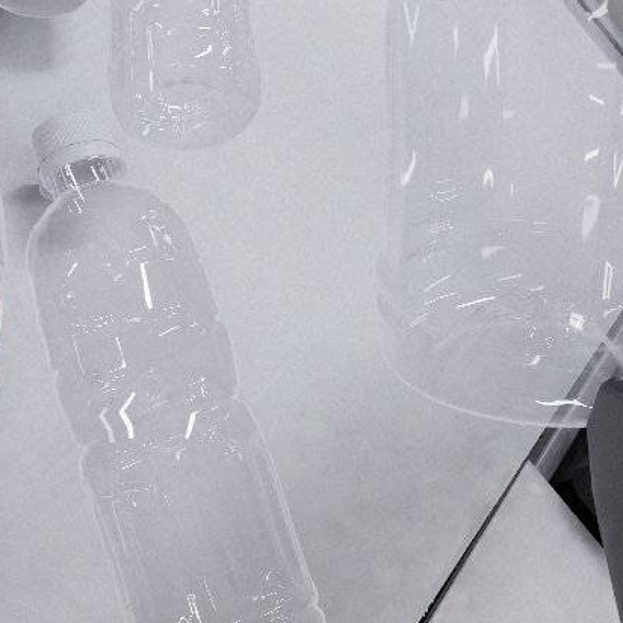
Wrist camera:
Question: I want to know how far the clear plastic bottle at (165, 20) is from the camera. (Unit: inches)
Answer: about 16.9 inches

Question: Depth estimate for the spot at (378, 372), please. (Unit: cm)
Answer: about 50.4 centimeters

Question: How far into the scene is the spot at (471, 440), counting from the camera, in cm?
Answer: about 52.1 centimeters

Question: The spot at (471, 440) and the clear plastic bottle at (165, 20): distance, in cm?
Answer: about 23.6 centimeters

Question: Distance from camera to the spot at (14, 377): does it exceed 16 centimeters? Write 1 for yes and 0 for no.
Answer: 1

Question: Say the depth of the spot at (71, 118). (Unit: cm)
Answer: about 40.0 centimeters

